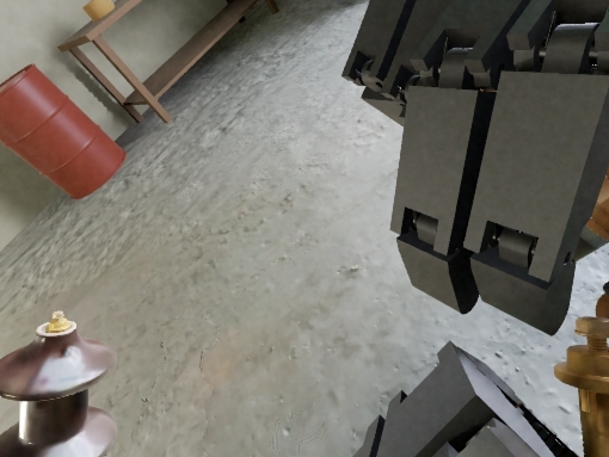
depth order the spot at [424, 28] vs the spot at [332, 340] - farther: spot at [332, 340]
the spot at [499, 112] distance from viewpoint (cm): 10
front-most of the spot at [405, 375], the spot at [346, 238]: spot at [405, 375]
